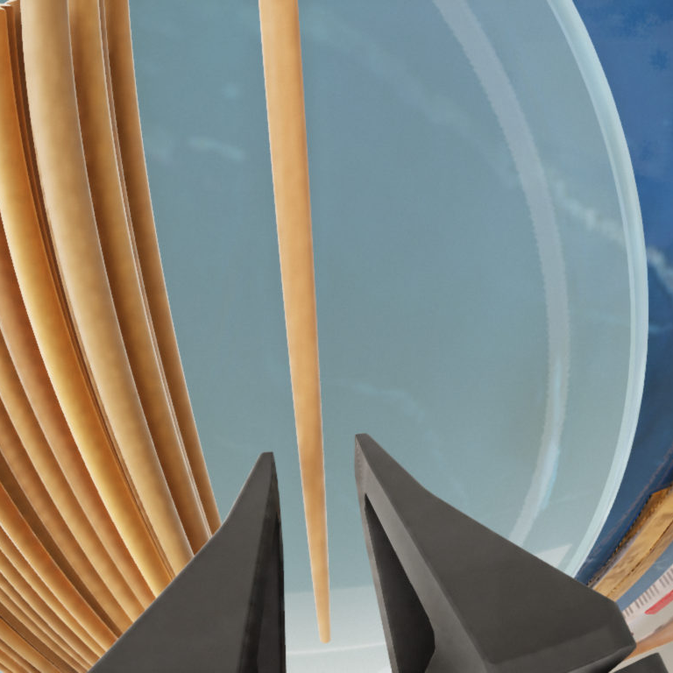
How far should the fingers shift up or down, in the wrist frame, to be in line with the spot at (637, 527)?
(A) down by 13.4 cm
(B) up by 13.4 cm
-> (A)
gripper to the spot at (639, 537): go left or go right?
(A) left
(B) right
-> (B)
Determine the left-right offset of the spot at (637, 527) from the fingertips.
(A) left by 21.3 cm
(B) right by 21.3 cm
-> (B)
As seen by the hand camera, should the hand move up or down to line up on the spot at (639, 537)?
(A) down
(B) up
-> (A)
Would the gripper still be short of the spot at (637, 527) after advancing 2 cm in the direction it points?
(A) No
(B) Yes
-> (B)
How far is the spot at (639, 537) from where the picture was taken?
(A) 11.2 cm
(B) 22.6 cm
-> (B)
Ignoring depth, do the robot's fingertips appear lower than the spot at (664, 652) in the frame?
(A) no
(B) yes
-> (A)
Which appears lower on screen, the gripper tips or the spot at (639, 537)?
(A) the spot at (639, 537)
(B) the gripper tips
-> (A)
